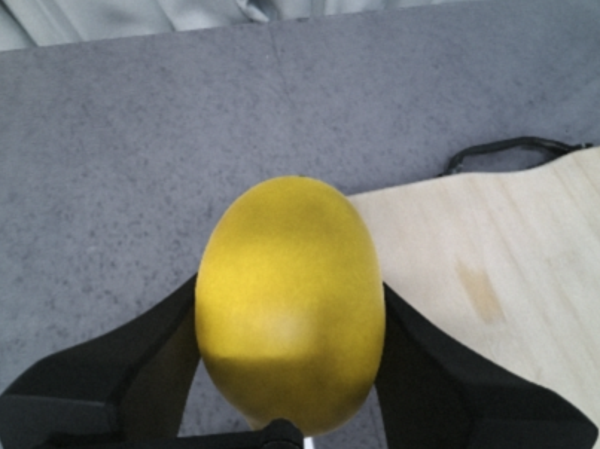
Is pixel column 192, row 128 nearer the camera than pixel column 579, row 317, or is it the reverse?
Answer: pixel column 579, row 317
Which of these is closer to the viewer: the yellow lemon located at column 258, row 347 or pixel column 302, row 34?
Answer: the yellow lemon located at column 258, row 347
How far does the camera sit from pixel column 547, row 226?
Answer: approximately 196 mm
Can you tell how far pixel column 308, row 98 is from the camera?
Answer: approximately 240 mm
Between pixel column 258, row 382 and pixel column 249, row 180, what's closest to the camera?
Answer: pixel column 258, row 382
